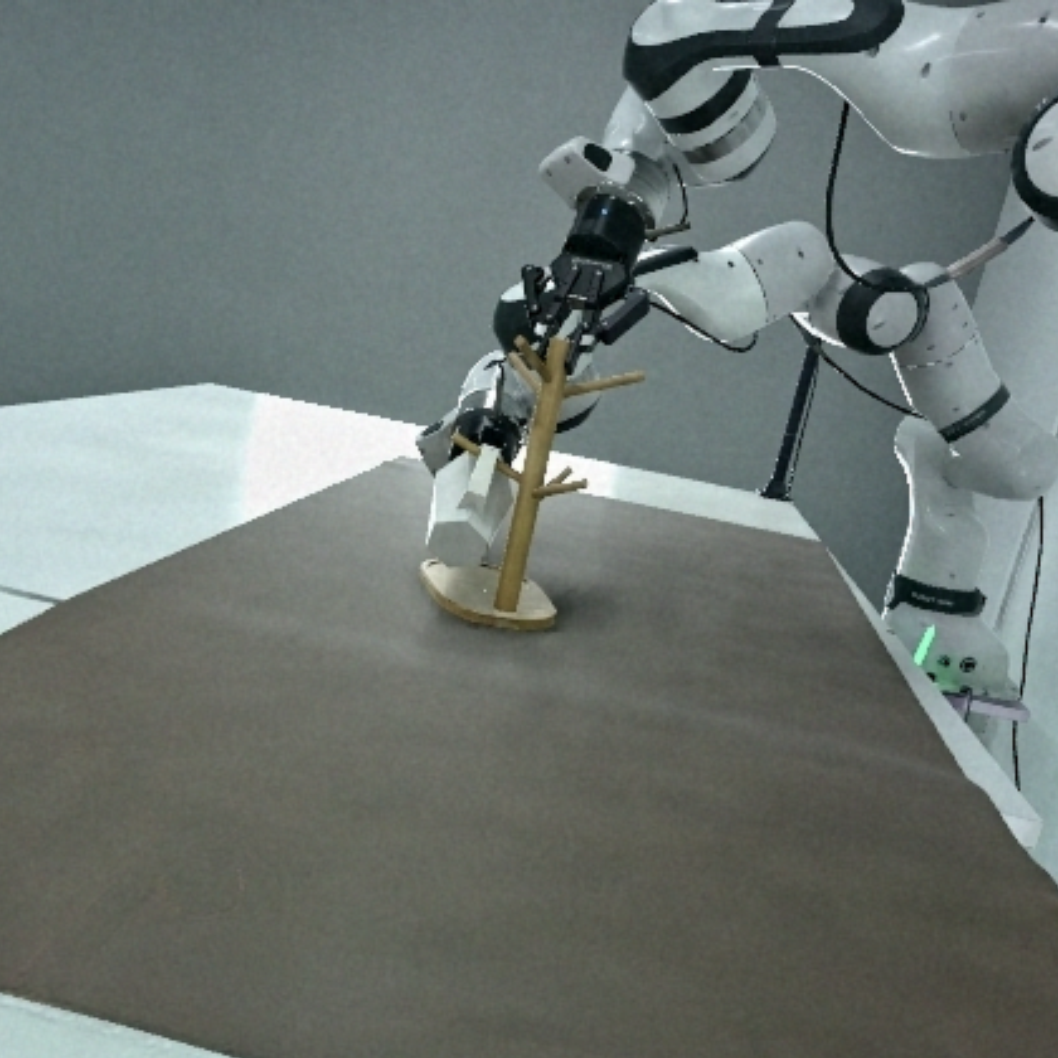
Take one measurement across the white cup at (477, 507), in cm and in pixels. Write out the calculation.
Physical size ~ 8.0 cm
Endpoints: (433, 501), (508, 512)
Size in pixels = sqrt((508 - 433)**2 + (512 - 501)**2) = 76 px
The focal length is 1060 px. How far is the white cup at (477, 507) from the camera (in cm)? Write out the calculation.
Distance = focal length * physical size / size in pixels = 1060 * 8.0 / 76 = 111.6 cm
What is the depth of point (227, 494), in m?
1.44
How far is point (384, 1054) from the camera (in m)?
0.47
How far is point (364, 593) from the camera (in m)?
1.13
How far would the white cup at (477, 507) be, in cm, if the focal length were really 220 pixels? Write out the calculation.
Distance = focal length * physical size / size in pixels = 220 * 8.0 / 76 = 23.2 cm
